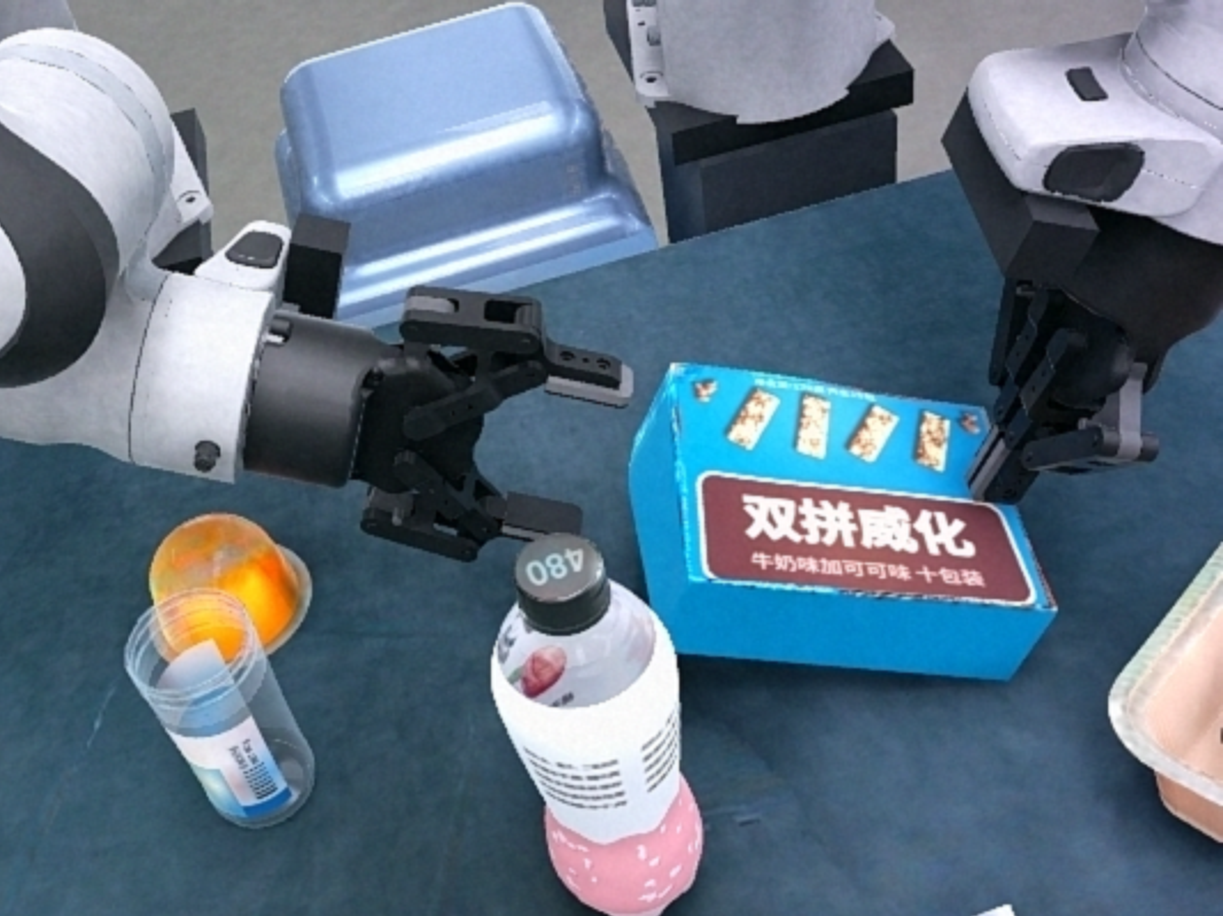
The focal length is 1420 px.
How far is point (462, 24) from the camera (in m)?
1.113
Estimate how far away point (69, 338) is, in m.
0.509
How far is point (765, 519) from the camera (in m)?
0.624
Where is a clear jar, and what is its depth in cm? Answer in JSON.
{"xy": [251, 719], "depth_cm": 61.2}
